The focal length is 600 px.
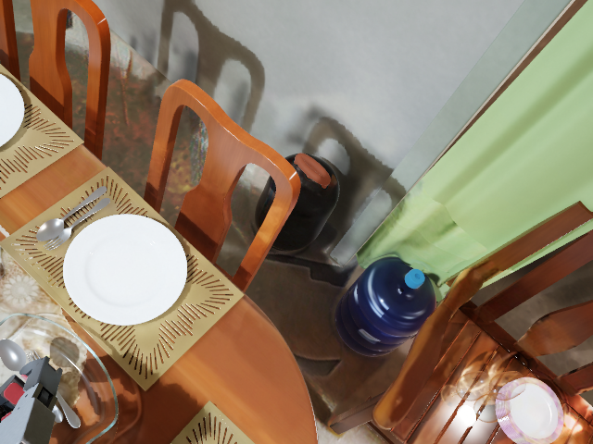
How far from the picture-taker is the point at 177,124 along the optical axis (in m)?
1.35

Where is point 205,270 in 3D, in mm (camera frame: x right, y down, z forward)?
(-210, 112, 1388)

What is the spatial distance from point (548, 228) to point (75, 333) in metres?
1.18

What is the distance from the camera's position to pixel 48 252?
131.3 centimetres

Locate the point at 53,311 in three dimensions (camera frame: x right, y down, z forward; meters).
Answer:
(-0.508, 0.187, 1.261)

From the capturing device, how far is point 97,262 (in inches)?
52.26

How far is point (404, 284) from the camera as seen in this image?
1925mm

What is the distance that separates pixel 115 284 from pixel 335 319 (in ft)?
3.60

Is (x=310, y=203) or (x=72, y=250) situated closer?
(x=72, y=250)

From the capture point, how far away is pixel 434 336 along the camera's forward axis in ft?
5.53

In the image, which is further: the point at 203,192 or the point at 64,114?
the point at 64,114

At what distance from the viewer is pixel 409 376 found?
1.61 meters

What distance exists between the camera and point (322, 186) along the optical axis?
2.05 m

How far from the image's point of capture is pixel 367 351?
2178 millimetres

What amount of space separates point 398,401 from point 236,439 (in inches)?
20.22

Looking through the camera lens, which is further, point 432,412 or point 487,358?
point 487,358

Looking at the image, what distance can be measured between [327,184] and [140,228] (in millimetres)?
817
